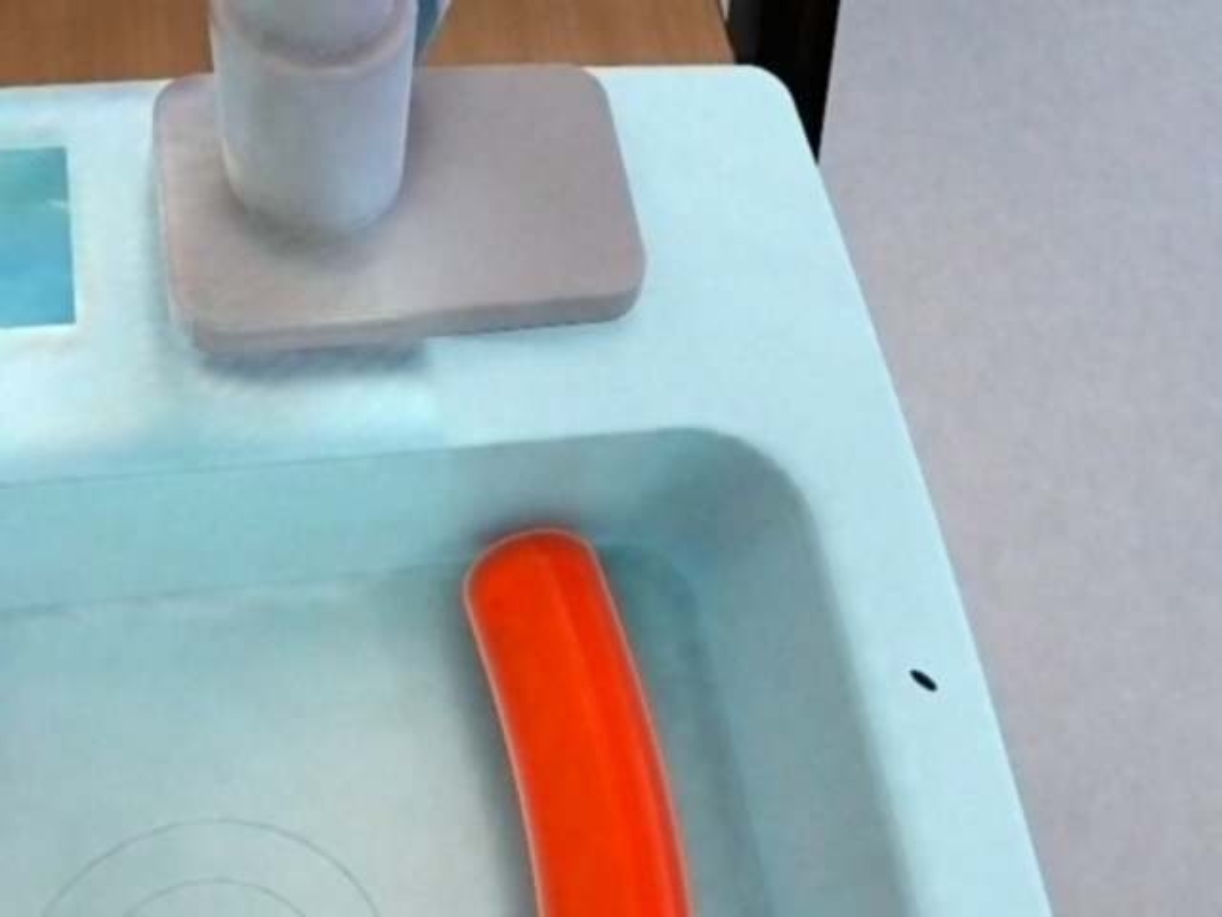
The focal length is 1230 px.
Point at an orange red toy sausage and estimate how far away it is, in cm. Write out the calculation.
Position in the image: (587, 736)
Opposite edges: (507, 748), (649, 714)
Size in pixels = √((649 − 507)² + (748 − 714)²) = 146 px
Real size ≈ 2.6 cm
Depth = focal length × real size ÷ size in pixels = 1230 × 2.6 ÷ 146 = 21.9 cm
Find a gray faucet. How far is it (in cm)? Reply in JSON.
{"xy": [560, 203], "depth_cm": 20.9}
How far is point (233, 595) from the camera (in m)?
0.238
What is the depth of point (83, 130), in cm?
20.3
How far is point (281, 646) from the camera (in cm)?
23.7
